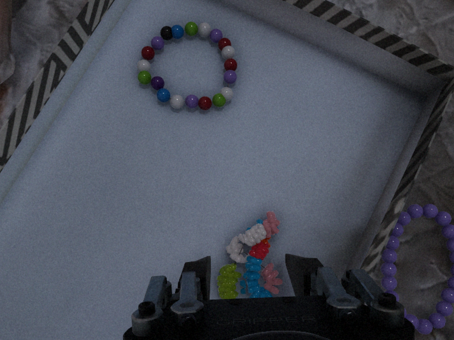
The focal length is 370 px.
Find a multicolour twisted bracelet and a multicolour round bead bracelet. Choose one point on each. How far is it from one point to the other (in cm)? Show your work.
Multicolour twisted bracelet: pixel (264, 231), depth ≈ 23.1 cm
Multicolour round bead bracelet: pixel (228, 49), depth ≈ 26.0 cm
Gap across the image ≈ 12.7 cm
Depth gap = 26.0 − 23.1 = 2.9 cm
Straight-line distance = √(gap across the image² + depth gap²) = √(12.7² + 2.9²) = 13.0 cm
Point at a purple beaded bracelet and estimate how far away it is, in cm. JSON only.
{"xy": [388, 272], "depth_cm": 23.8}
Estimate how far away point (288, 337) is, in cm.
8.8
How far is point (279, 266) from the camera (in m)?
0.245
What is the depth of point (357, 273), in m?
0.148
